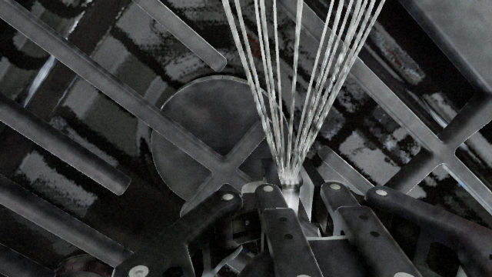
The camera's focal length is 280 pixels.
1. fingertips—pixel (197, 135) distance, in centimeters? Just the number.
7.2
2. Of pixel (200, 27) and pixel (78, 181), which do my fingertips lie closer to?
pixel (200, 27)
